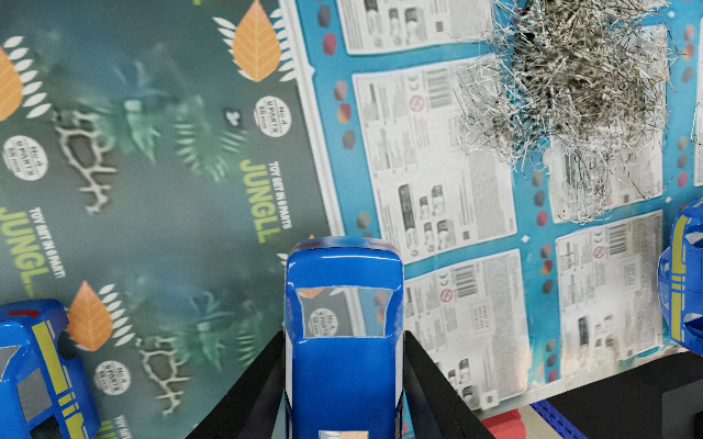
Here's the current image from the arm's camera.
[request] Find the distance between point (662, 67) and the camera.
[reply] 8.8 in
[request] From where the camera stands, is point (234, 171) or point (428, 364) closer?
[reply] Point (428, 364)
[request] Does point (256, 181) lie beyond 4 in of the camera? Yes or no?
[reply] Yes
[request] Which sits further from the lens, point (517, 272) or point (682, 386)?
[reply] Point (682, 386)
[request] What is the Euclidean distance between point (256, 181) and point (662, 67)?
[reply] 12.4 in
